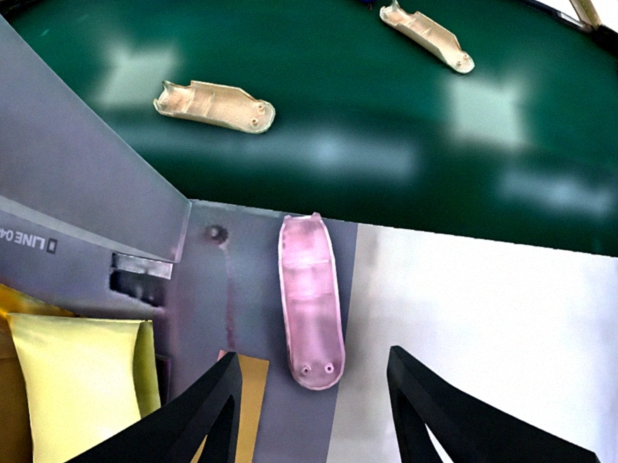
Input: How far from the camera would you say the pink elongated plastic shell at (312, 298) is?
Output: Roughly 17.1 centimeters
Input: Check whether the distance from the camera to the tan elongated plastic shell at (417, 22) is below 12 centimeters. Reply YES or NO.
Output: NO
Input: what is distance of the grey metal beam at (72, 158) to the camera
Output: Roughly 8.2 centimeters
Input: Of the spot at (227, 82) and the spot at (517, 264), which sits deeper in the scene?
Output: The spot at (227, 82)
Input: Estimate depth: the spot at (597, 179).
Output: Roughly 20.4 centimeters
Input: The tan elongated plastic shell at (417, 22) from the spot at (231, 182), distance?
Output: Roughly 21.3 centimeters
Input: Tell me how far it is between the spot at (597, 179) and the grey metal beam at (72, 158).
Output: Roughly 35.5 centimeters
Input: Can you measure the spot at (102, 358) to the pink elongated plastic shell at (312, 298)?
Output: Roughly 11.8 centimeters
